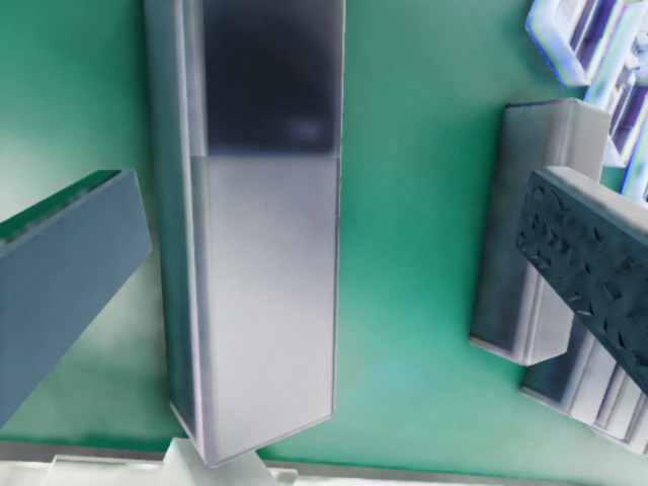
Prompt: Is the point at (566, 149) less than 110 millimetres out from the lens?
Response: no

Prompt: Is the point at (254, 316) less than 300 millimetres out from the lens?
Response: yes

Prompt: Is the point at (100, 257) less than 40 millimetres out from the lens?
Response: no

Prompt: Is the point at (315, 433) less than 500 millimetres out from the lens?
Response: yes

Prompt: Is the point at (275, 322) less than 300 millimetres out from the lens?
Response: yes

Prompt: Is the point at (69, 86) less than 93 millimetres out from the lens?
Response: no

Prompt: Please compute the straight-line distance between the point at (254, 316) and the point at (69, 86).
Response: approx. 94 millimetres

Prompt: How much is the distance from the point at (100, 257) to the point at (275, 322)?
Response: approx. 74 millimetres

